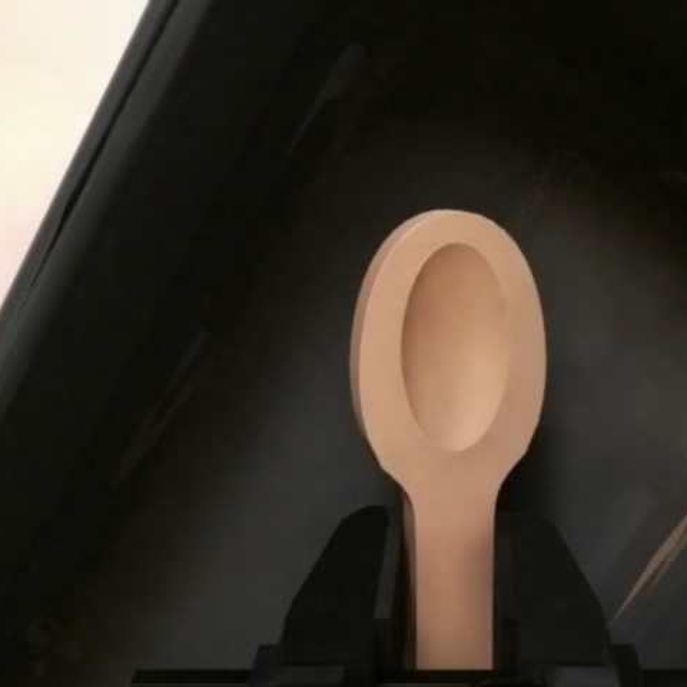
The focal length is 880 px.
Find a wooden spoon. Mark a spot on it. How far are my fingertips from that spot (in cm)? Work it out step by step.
Where the fingertips would meet: at (449, 556), depth: about 17.5 cm
Wooden spoon: at (440, 331), depth: about 16.0 cm
Ahead = object depth - fingertip depth = 16.0 - 17.5 = -1.5 cm
Right of the fingertips: about -0.2 cm
Down from the fingertips: about -4.4 cm
Distance = sqrt(ahead^2 + right^2 + down^2) = sqrt((-1.5)^2 + (-0.2)^2 + (-4.4)^2) = 4.7 cm
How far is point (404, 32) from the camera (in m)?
0.184
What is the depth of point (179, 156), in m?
0.148
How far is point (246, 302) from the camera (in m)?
0.200
